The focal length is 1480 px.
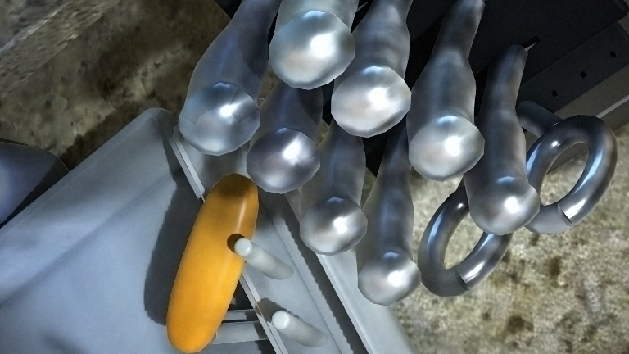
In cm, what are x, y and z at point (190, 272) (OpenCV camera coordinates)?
(-6.0, 4.6, 71.7)

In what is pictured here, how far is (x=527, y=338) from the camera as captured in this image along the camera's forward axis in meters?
0.739

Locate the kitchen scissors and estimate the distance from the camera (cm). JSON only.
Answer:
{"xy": [602, 169], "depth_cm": 53.9}

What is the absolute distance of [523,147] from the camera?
20.06 inches

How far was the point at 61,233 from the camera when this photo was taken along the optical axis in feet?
2.734

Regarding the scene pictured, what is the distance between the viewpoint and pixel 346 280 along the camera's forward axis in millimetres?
707

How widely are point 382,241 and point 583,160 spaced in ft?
0.811

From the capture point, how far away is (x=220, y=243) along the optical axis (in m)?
0.709

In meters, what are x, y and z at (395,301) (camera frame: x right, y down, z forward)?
(0.027, 0.042, 0.499)

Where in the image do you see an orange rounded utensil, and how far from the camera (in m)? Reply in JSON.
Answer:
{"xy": [201, 260], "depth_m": 0.714}

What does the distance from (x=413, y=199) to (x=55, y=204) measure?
19.2 centimetres

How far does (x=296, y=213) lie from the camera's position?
0.708 m

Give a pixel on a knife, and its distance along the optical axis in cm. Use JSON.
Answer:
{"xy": [500, 183], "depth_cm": 47.4}

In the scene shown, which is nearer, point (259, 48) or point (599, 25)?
point (259, 48)

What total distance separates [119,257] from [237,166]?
11.4cm

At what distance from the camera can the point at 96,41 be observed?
2.905ft

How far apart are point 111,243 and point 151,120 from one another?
0.115m

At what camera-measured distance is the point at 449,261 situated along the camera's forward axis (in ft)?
2.500

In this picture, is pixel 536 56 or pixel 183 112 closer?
pixel 183 112

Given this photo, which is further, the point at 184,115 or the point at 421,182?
the point at 421,182
